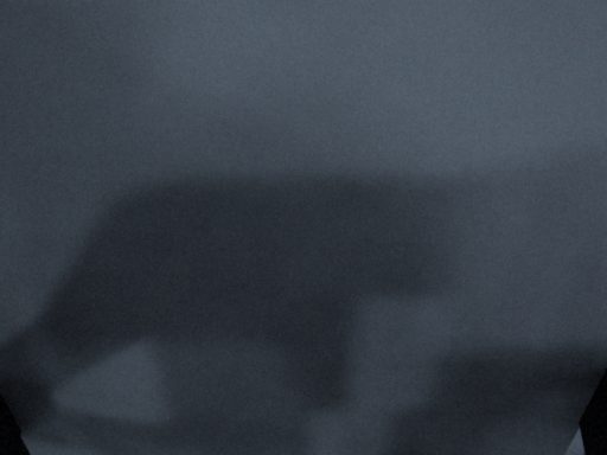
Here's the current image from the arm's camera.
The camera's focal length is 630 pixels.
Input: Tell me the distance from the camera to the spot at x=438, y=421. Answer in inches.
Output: I'd estimate 4.2 inches.
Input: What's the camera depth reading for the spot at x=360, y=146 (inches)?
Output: It's 2.7 inches away.
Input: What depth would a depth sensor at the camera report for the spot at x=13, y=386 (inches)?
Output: 3.9 inches.
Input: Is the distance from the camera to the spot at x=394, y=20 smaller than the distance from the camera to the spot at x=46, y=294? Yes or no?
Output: Yes.
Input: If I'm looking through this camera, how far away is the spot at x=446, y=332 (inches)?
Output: That's 3.6 inches.
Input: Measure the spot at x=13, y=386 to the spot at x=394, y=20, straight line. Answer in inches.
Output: I get 3.1 inches.
